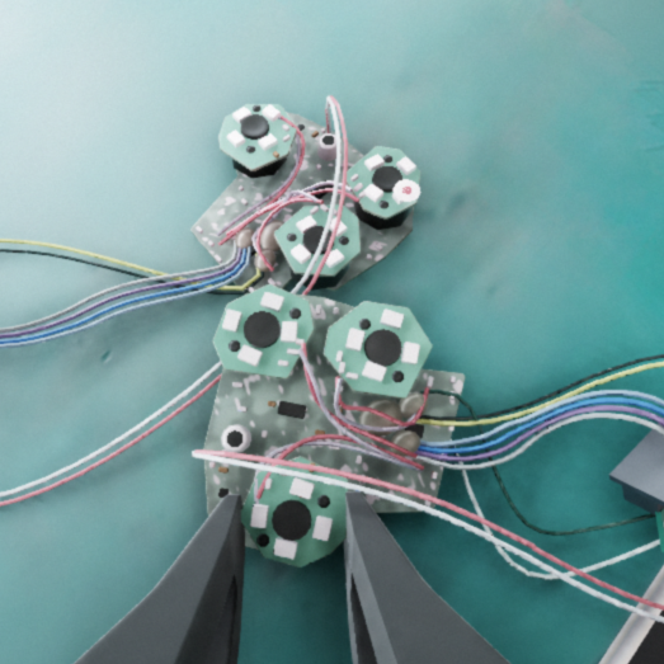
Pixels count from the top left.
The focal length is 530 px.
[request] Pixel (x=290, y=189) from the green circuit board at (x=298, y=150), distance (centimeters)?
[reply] 1.1 cm.
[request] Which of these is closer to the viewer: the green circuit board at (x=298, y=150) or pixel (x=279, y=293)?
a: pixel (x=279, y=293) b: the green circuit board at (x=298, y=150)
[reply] a
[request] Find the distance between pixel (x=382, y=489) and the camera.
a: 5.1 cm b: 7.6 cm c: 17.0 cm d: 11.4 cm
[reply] d
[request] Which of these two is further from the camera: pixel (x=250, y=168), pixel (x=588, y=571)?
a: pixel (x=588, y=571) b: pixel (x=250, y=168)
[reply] b
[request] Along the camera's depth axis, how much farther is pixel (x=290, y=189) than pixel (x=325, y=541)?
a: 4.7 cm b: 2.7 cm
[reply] a
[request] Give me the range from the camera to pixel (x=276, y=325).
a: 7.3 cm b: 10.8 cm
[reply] b
